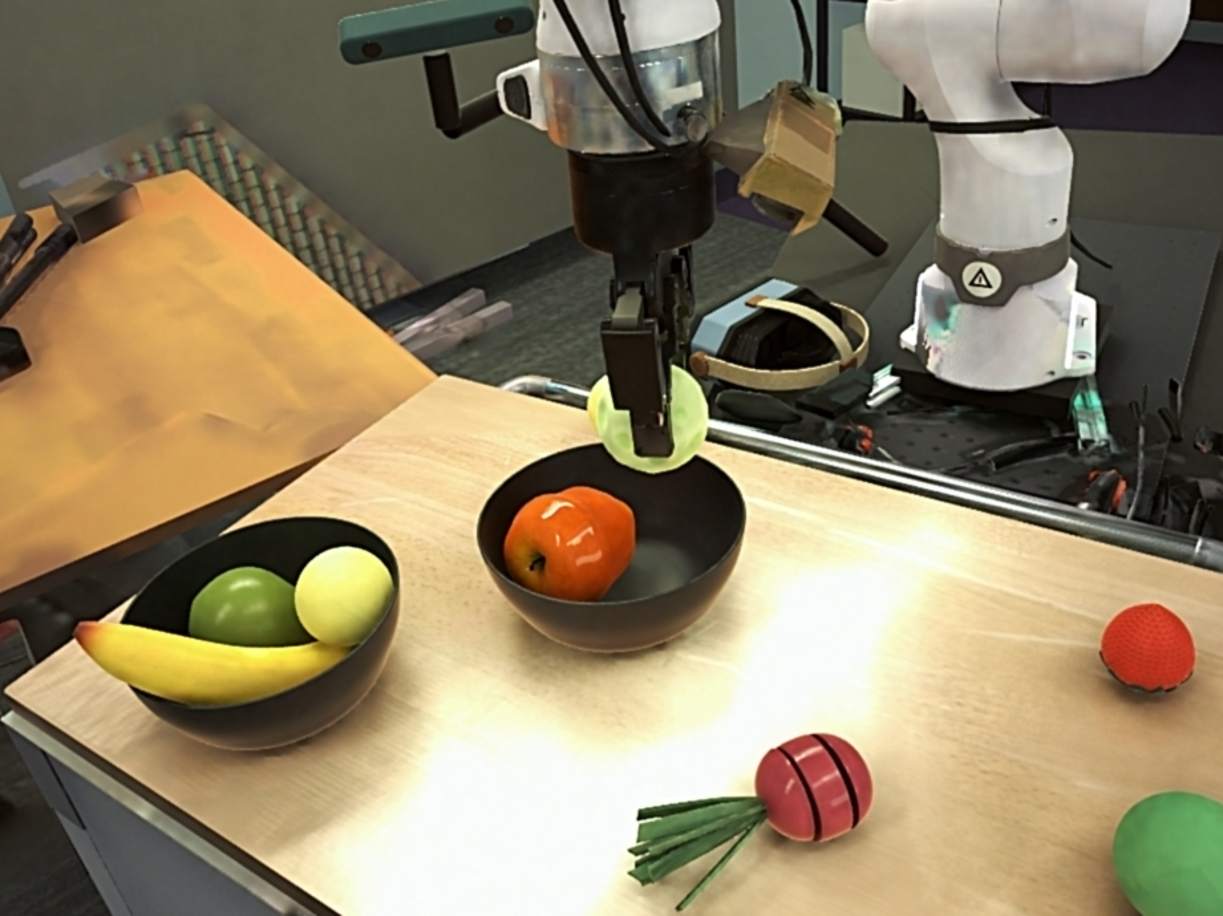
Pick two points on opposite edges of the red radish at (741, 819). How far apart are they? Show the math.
Real span ~ 12.6 cm
Endpoints: (628, 874), (864, 761)
Span in pixels = sqrt((864 - 628)**2 + (874 - 761)**2) = 262 px
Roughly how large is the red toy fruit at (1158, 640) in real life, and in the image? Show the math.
Real span ~ 4.7 cm
Endpoints: (1118, 681), (1180, 619)
Span in pixels = sqrt((1180 - 1118)**2 + (681 - 619)**2) = 88 px
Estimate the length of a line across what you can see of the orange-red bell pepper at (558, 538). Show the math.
Real span ~ 8.0 cm
Endpoints: (512, 523), (629, 562)
Span in pixels = sqrt((629 - 512)**2 + (562 - 523)**2) = 123 px
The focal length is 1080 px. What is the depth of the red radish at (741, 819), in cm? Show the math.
Depth = focal length * real span / span in pixels = 1080 * 12.6 / 262 = 51.9 cm
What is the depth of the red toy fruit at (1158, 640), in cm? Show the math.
Depth = focal length * real span / span in pixels = 1080 * 4.7 / 88 = 57.7 cm
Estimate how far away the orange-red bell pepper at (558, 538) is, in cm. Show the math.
Depth = focal length * real span / span in pixels = 1080 * 8.0 / 123 = 70.2 cm
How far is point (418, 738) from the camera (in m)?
0.632
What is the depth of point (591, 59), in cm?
45.8
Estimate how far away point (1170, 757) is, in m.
0.559
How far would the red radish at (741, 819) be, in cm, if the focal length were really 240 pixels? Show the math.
Depth = focal length * real span / span in pixels = 240 * 12.6 / 262 = 11.5 cm
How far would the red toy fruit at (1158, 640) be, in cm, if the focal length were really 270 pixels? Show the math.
Depth = focal length * real span / span in pixels = 270 * 4.7 / 88 = 14.4 cm
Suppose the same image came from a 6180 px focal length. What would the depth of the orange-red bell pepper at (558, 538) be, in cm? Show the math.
Depth = focal length * real span / span in pixels = 6180 * 8.0 / 123 = 402.0 cm
